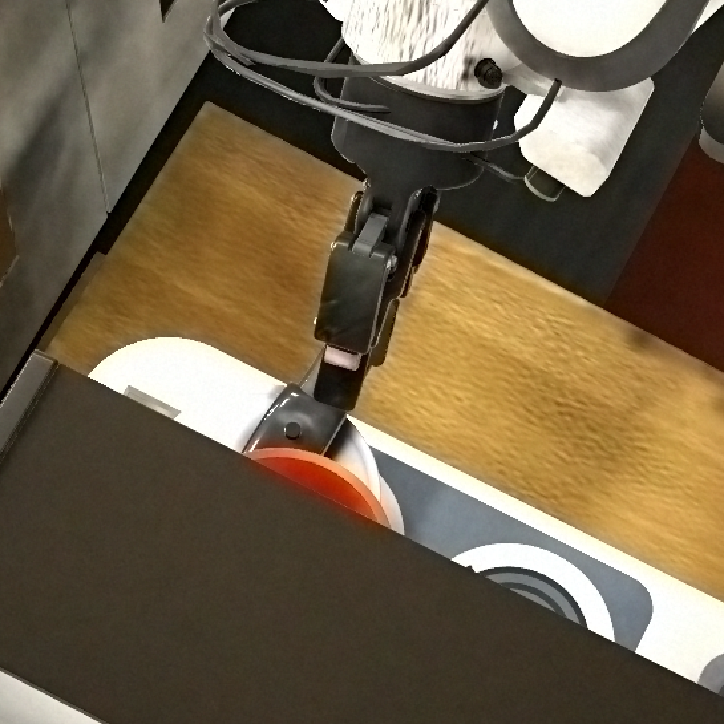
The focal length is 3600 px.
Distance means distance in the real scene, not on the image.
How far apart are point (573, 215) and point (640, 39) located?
1515 millimetres

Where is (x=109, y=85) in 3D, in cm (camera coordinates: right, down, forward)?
(-20.0, -21.9, 285.5)

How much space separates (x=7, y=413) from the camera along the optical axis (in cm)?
166.5

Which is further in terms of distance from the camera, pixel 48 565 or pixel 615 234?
pixel 615 234

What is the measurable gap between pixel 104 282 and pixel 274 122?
18.20 inches

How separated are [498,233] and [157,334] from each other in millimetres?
491

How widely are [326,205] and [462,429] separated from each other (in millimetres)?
203

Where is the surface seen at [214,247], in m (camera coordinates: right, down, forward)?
(-0.109, -0.084, 2.661)

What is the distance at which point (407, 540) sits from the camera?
1652 millimetres

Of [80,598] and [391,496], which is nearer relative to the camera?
[80,598]

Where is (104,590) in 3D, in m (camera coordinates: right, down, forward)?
(-0.118, 0.104, 1.641)

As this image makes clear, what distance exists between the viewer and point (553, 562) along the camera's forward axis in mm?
2035

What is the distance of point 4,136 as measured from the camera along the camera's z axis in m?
2.668

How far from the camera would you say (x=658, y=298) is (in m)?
3.020

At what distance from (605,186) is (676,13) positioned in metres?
1.529

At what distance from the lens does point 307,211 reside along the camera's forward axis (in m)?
2.672

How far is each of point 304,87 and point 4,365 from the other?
371mm

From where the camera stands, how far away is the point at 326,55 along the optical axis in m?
3.097

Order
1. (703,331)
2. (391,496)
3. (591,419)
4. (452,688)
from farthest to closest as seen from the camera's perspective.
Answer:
(703,331) > (591,419) > (391,496) > (452,688)

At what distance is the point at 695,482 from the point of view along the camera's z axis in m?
2.601

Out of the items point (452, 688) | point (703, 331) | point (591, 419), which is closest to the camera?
point (452, 688)

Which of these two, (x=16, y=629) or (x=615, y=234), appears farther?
(x=615, y=234)

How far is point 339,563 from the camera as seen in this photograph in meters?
1.647
